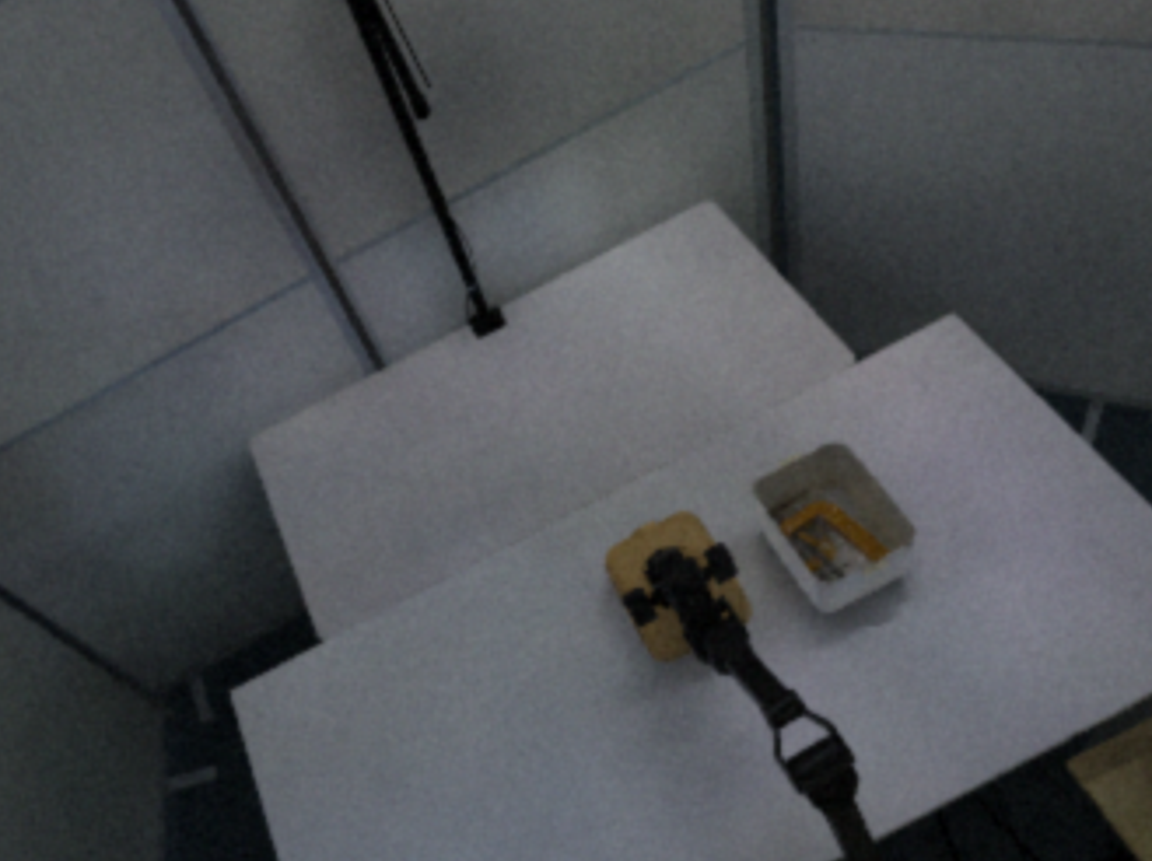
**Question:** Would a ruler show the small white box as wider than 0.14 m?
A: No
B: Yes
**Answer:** B

